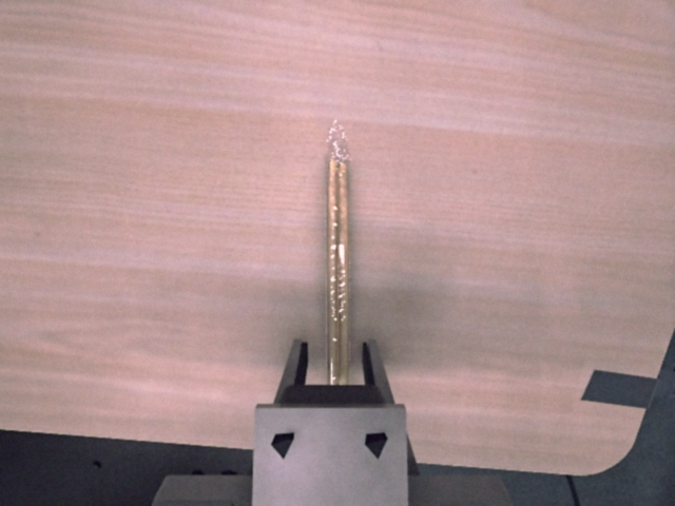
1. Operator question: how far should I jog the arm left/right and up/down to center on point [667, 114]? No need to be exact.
Right: 6 inches, up: 5 inches
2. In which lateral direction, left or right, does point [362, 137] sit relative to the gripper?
Right
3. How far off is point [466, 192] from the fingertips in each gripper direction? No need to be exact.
Right: 3 inches, up: 3 inches, forward: 1 inch
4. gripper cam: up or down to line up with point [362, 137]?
Up
